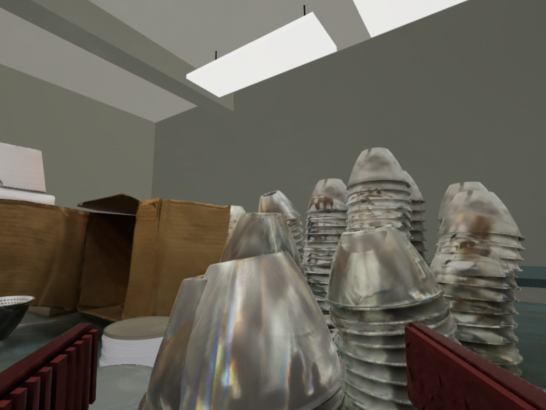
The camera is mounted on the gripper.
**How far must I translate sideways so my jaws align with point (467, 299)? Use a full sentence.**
Lining my fingers up with point (467, 299) takes a sideways move of 21.1 centimeters right.

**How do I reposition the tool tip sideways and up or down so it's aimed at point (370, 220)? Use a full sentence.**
Relative to where the gripper currently aims, point (370, 220) lies 15.0 centimeters right and 3.6 centimeters up.

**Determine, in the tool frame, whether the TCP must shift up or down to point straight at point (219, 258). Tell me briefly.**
It's down.

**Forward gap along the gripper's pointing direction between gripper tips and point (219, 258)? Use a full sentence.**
Only counting the approach direction, point (219, 258) is forward of the fingertip plane by 32.6 centimeters.

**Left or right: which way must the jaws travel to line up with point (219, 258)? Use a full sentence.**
The lateral correction needed for point (219, 258) is to the left.

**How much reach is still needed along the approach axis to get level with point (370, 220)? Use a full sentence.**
Ignoring sideways offset, point (370, 220) is ahead of the fingertips along the approach axis by 25.7 centimeters.

